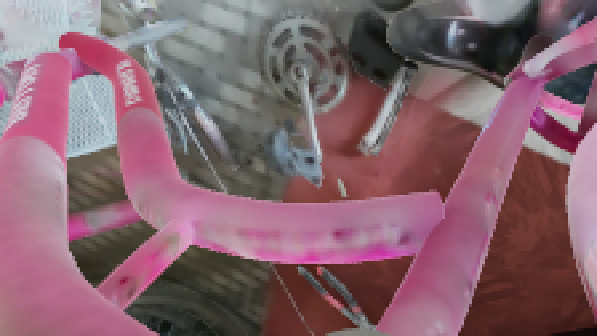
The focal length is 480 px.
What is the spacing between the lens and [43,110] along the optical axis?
1.233 ft

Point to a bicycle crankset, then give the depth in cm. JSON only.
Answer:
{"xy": [310, 169], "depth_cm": 74.9}

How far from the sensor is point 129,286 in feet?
0.661

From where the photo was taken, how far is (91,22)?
62.8cm

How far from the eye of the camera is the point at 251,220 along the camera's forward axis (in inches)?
8.74

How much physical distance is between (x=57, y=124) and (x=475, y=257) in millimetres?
308

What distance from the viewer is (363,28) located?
2.129 feet

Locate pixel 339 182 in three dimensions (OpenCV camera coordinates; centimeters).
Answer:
(7.2, 2.9, 80.3)

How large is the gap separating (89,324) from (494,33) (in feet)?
1.565

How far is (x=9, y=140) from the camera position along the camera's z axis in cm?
32.2

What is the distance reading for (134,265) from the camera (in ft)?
0.684

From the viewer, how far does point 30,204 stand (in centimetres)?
24.4

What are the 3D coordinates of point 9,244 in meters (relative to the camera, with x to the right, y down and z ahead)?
(-0.120, 0.033, 0.208)

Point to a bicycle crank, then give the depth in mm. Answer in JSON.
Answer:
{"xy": [361, 44], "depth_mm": 655}
